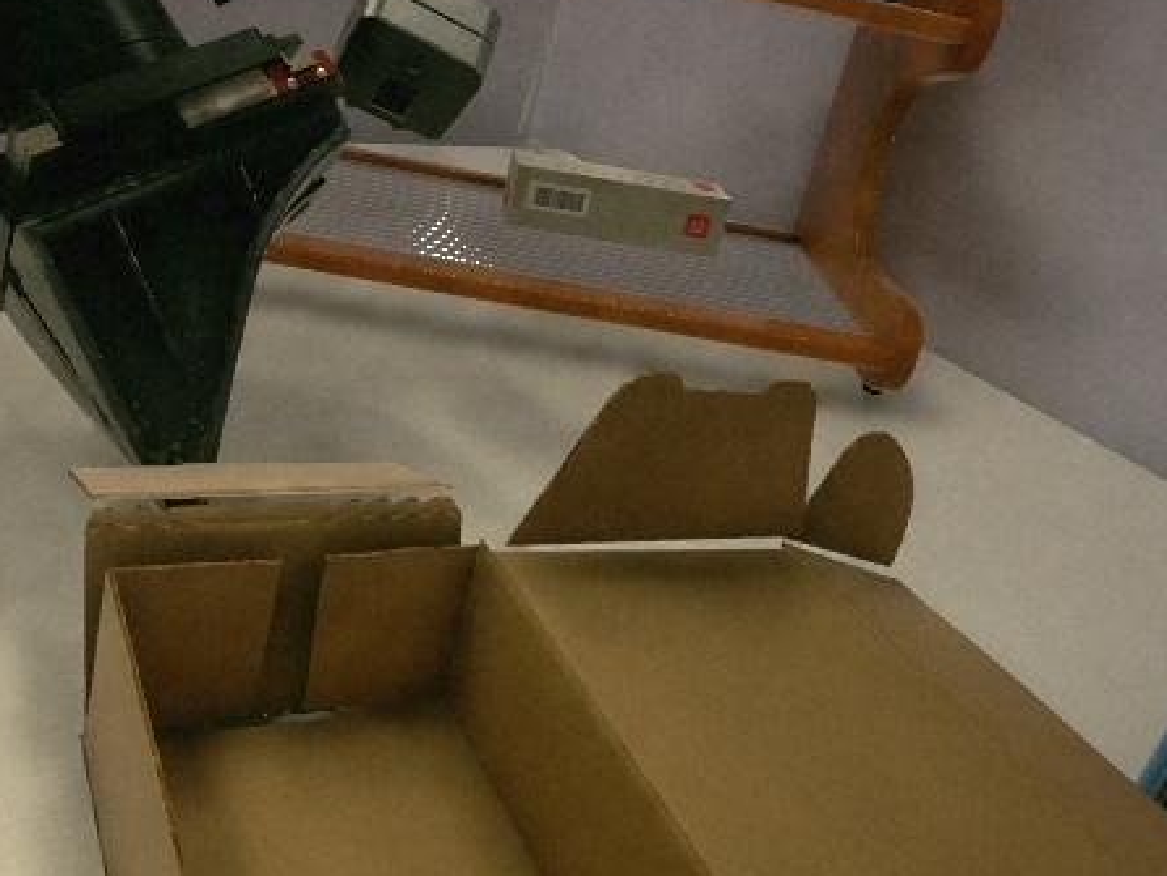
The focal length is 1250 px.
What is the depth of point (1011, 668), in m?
0.403
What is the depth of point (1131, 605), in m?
0.459
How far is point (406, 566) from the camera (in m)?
0.296
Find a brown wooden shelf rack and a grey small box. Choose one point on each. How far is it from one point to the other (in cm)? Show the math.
Brown wooden shelf rack: pixel (485, 257), depth ≈ 57.0 cm
Grey small box: pixel (634, 218), depth ≈ 62.5 cm
Offset across the image ≈ 7.9 cm
Depth offset = 62.5 − 57.0 = 5.5 cm
Distance = √(offset across the image² + depth offset²) = √(7.9² + 5.5²) = 9.6 cm
